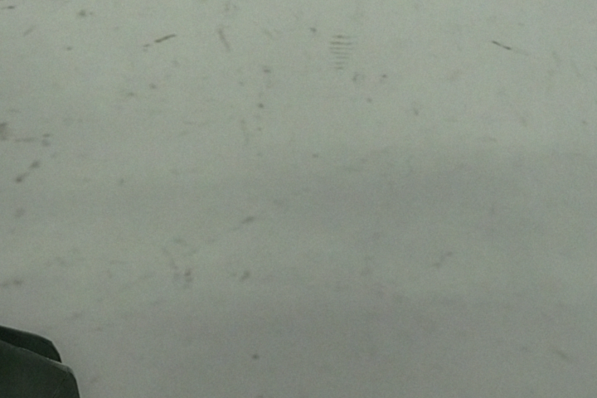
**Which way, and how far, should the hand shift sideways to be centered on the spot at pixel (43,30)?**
Should be 9.7 cm left.

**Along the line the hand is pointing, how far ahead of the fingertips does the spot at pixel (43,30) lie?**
That'd be 10.8 cm.

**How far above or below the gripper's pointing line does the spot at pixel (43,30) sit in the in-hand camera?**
Estimate: 2.1 cm up.

